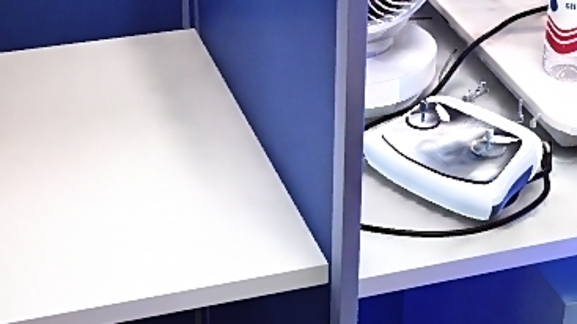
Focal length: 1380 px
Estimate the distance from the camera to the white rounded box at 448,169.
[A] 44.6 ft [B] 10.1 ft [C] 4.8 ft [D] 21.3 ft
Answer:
[C]
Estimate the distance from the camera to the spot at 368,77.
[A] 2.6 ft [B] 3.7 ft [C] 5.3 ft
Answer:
[C]
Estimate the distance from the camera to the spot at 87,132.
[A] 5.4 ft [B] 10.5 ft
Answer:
[A]
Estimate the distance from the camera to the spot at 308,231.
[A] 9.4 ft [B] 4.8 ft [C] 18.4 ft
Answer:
[B]
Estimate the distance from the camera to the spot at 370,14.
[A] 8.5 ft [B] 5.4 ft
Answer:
[B]
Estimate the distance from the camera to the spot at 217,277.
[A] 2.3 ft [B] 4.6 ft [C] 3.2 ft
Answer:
[B]
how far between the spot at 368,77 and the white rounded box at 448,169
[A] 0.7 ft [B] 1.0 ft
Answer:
[A]
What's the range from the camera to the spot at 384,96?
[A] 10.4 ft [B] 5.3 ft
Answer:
[B]
